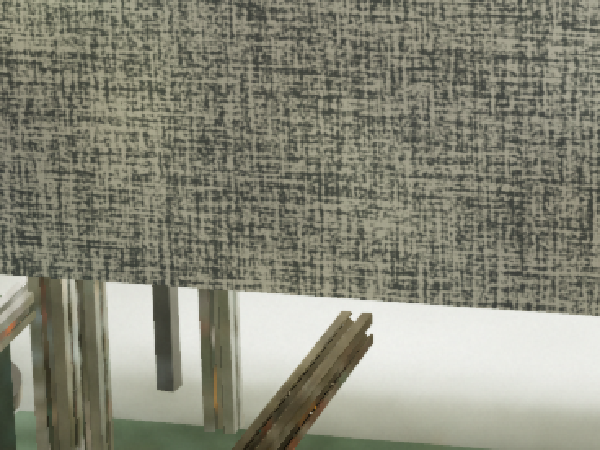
**What distance is the surface at (476,333) from the camera at? Report lengths in m.**
4.35

**the surface at (282,367) or the surface at (77,123) nearer to camera**
surface at (77,123)

**The surface at (594,186) and the surface at (501,333): which one is nearer to the camera?**
surface at (594,186)

**What depth would a depth sensor at the camera report for the surface at (172,178)? Report lengths in m.**
2.49

**What is the depth value of the surface at (328,273)? Report lengths in m.**
2.48

**Say how far the surface at (501,333) is from the surface at (328,273). Report lengths in m.**
1.89

**How far apart, point to point, are the surface at (282,367) and the surface at (77,123)? Report lengths in m.**
1.78

